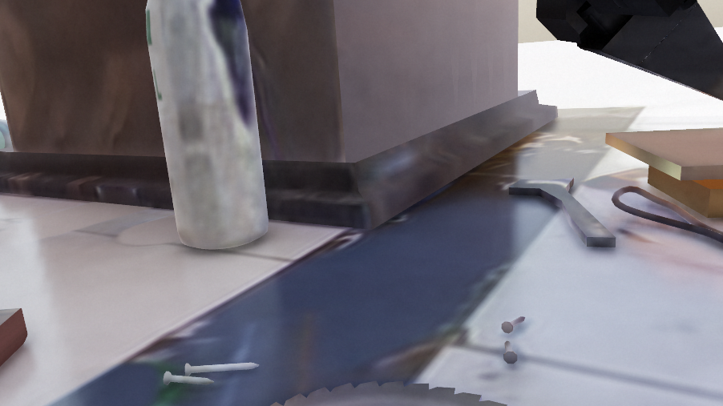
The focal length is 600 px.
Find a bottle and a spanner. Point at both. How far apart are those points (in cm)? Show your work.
Bottle: pixel (220, 72), depth ≈ 35.8 cm
Spanner: pixel (590, 227), depth ≈ 35.2 cm
Offset across the image ≈ 23.7 cm
Depth offset = 35.8 − 35.2 = 0.6 cm
Straight-line distance = √(offset across the image² + depth offset²) = √(23.7² + 0.6²) = 23.7 cm
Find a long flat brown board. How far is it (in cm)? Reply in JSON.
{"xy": [684, 157], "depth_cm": 35.7}
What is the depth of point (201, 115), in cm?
36.1
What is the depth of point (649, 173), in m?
0.450
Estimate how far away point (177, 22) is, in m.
0.347
